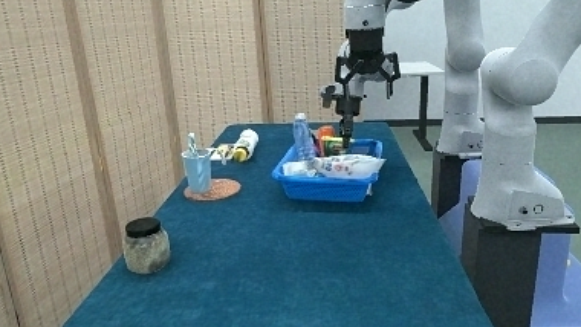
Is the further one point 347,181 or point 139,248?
point 347,181

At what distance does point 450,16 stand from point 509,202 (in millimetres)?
668

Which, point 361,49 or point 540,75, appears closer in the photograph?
point 540,75

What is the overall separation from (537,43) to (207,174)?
0.871m

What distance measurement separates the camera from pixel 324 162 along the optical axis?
1.137 metres

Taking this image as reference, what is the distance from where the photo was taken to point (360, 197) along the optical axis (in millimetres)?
1178

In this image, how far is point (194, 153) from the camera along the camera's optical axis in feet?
4.050

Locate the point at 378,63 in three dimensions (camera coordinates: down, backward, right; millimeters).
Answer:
(-224, -999, 197)

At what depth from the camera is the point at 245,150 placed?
151.5cm

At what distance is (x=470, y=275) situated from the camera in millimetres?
1118

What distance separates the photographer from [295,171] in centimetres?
119.9

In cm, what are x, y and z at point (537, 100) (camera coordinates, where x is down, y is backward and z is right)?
(-12.6, -87.5, 49.0)

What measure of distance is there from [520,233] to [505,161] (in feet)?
0.567

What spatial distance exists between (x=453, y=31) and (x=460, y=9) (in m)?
0.067

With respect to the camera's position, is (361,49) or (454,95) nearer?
(361,49)

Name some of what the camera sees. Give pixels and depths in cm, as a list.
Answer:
- glass jar (155, 255): 91.5 cm
- blue basket (320, 193): 119.3 cm
- white packet (353, 162): 112.6 cm
- brown round woven coaster (217, 193): 128.3 cm

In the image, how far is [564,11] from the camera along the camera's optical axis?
2.890 feet

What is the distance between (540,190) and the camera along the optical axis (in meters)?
1.000
